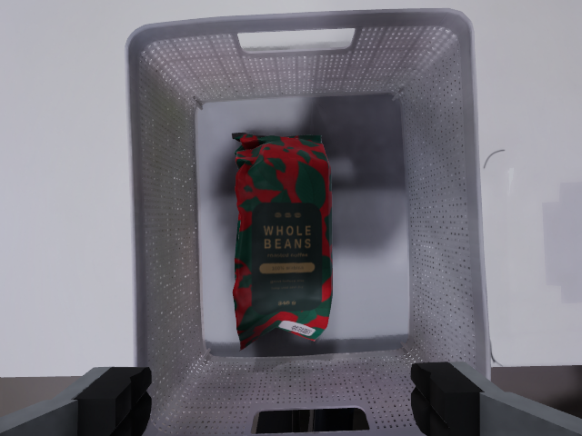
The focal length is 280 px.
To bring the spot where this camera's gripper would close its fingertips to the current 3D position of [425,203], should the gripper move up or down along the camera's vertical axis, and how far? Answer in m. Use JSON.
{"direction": "up", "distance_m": 0.067}

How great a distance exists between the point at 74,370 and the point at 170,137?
312 millimetres

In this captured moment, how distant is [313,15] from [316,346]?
0.338 metres

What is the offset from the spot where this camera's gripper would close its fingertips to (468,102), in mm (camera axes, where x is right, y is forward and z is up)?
(146, 141, 144)

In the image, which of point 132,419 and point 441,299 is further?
point 441,299

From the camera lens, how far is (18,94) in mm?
349

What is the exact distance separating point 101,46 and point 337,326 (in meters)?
0.455

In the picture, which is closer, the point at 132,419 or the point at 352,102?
the point at 132,419

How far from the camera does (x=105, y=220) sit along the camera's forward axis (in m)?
0.346

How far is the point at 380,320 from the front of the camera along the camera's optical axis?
1.105 feet

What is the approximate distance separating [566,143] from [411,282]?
260mm

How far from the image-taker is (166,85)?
0.279 metres

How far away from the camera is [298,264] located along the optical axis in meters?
0.259

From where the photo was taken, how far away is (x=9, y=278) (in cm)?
34.5

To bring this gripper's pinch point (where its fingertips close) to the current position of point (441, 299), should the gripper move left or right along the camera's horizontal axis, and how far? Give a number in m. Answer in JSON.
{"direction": "right", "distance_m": 0.149}

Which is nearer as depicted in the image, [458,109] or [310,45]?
[458,109]

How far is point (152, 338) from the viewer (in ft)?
0.789

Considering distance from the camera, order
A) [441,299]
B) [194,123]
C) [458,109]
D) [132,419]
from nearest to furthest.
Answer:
1. [132,419]
2. [458,109]
3. [441,299]
4. [194,123]

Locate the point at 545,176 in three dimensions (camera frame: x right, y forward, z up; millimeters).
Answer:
(313, 342, 51)

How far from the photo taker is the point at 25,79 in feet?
1.145

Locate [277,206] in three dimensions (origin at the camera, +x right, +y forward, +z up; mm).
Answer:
(-12, 255, 10)

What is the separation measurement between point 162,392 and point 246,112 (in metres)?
0.309

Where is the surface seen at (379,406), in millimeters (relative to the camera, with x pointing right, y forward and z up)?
(80, 251, -170)

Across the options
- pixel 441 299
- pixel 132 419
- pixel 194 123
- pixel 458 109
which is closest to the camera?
pixel 132 419

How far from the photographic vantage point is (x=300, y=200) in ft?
0.845

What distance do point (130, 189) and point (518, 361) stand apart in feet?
1.533

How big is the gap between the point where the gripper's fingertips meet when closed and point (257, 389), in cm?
23.6
